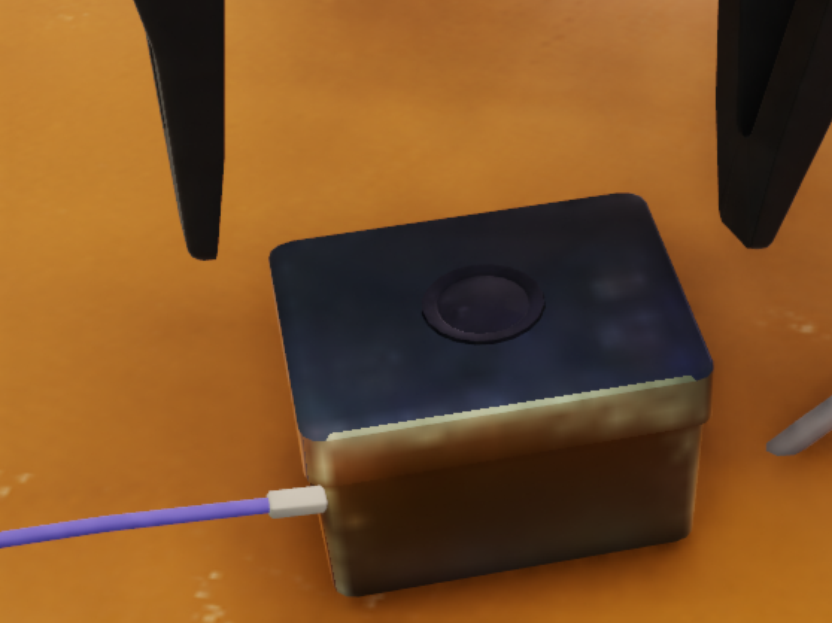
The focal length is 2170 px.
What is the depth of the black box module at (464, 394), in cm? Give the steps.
Actual span ≈ 5.3 cm
Edge pixels: (295, 424), (709, 352)
Span in pixels = √((709 - 295)² + (424 - 352)²) = 420 px
Distance = focal length × actual span / span in pixels = 2170 × 5.3 / 420 = 27.4 cm
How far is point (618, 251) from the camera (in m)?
0.293
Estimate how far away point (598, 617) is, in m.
0.280
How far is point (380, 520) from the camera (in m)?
0.276
